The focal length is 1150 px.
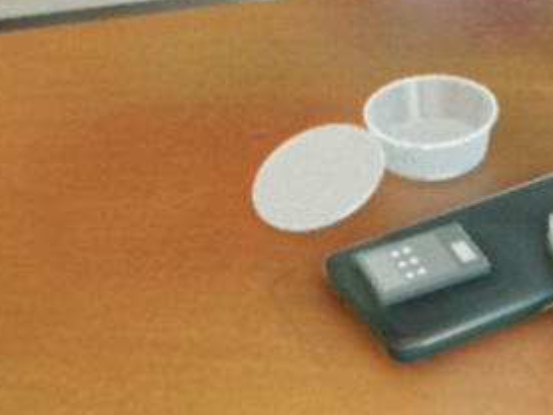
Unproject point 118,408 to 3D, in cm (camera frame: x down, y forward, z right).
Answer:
(8.7, 49.6, -6.8)

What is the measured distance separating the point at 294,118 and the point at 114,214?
0.124 m

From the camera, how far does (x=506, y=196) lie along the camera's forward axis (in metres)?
0.562

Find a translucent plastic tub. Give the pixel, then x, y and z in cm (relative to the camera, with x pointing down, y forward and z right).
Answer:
(438, 150), at (-2.9, 58.8, 8.3)

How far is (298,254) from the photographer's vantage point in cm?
56.7

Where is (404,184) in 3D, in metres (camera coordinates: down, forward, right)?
(-0.012, 0.605, 0.068)

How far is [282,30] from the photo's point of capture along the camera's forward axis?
2.486ft

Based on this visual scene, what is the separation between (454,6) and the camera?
0.759m

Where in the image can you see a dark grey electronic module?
(398, 268)

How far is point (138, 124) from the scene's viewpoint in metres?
0.683

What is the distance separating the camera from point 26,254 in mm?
593

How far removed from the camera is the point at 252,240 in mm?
581

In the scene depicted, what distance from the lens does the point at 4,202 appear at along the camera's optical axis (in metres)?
0.633
